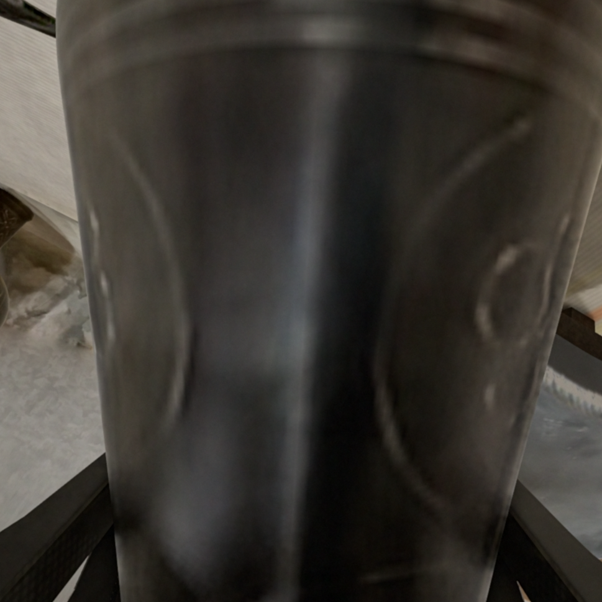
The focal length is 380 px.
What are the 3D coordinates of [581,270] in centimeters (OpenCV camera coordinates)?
(31.1, -3.4, 42.4)

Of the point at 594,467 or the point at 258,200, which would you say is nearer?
the point at 258,200

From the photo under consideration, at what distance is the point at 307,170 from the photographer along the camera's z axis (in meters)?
0.04

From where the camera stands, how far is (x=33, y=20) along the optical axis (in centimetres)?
31.7

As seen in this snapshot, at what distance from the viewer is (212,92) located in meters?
0.04

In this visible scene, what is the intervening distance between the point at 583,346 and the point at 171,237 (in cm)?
27.0

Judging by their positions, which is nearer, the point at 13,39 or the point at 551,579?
the point at 551,579

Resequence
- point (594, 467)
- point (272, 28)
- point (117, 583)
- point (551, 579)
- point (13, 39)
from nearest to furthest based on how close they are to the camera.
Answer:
1. point (272, 28)
2. point (551, 579)
3. point (117, 583)
4. point (594, 467)
5. point (13, 39)

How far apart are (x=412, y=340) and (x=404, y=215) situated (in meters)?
0.01

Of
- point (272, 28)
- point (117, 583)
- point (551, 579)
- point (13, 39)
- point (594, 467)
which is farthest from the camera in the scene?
point (13, 39)

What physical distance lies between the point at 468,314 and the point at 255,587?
40 millimetres

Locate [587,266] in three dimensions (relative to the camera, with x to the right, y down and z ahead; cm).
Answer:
(31.1, -3.8, 41.5)

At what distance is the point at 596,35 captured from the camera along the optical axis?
0.04 meters

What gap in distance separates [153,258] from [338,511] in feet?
0.11

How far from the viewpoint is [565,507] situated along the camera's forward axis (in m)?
0.23

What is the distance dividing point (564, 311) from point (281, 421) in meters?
0.56

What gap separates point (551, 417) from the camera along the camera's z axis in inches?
7.58

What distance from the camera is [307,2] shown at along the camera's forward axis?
0.03 m

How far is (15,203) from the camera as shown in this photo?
1118 mm

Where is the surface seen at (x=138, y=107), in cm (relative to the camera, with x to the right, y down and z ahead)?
(-1.7, -2.0, 4.0)

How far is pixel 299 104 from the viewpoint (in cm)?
3.5

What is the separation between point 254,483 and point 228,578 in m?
0.01

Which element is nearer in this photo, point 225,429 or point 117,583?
point 225,429
